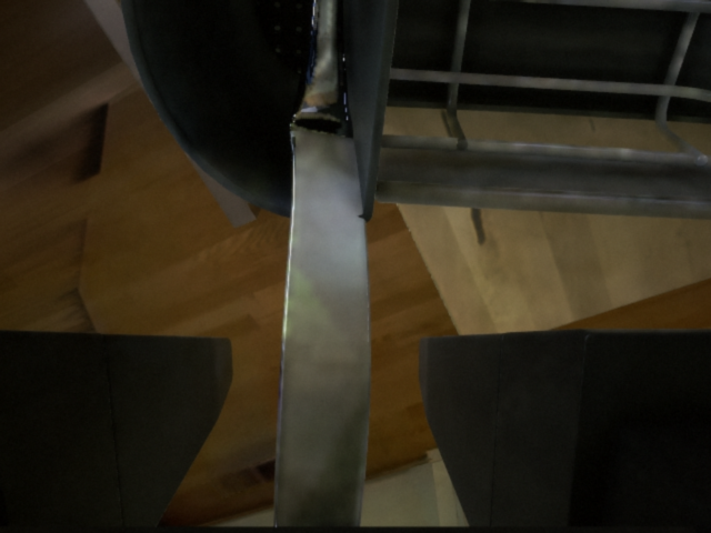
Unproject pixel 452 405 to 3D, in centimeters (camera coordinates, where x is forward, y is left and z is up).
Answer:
(9.4, -1.7, -2.5)

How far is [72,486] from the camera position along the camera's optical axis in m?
0.07

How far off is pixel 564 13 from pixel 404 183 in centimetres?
10.9

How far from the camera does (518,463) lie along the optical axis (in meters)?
0.07

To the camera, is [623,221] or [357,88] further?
[623,221]

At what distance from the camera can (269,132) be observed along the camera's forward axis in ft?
0.49

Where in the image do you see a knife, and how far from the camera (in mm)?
[320,199], 131 mm

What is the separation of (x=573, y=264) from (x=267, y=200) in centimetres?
23.7

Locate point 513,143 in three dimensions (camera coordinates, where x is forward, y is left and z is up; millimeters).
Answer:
(191, -57, 44)

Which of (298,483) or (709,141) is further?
(709,141)

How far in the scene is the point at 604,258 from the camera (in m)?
0.31

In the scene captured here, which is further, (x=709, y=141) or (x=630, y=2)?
(x=709, y=141)

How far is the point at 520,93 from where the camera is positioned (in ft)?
0.74

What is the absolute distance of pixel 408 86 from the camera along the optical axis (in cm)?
22.3

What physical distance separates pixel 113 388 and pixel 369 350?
6.5cm

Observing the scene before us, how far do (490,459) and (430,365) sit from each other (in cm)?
3.2

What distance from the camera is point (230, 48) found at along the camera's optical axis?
151mm

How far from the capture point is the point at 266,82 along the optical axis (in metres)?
0.17
